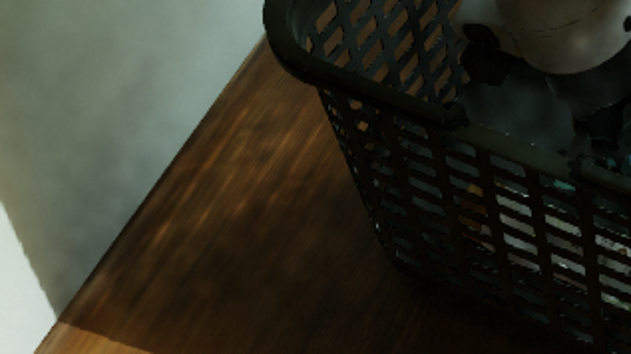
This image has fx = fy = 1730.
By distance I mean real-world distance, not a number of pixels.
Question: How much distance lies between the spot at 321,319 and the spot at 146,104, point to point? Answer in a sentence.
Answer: It's about 0.22 m.

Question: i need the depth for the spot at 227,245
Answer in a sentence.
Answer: That's 1.38 m.

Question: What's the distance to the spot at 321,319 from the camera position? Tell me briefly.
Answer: Depth: 1.32 m.

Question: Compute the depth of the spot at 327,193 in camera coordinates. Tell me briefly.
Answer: 1.40 m or so.

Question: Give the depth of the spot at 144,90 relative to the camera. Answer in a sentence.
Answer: It's 1.38 m away.

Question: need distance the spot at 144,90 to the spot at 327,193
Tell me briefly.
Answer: Somewhere around 0.17 m.

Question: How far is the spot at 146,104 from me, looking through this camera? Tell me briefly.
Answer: 1.39 m or so.

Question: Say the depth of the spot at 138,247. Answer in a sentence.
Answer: I'd estimate 1.39 m.

